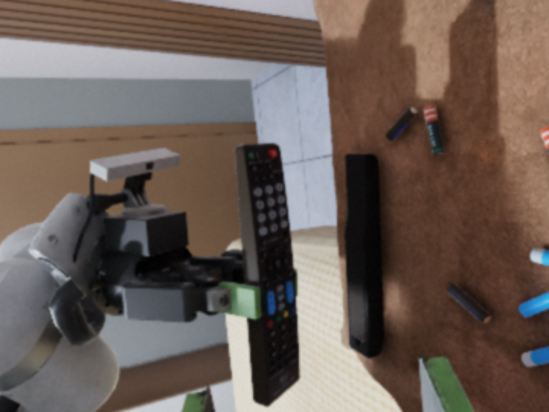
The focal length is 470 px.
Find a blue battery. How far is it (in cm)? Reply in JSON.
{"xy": [537, 354], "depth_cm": 34.5}
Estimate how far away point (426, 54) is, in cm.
42.7
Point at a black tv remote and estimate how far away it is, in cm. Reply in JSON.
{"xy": [366, 188], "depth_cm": 50.3}
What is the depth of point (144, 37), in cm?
141.1
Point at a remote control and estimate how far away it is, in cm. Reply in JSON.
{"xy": [278, 365], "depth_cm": 36.8}
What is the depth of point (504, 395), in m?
0.39
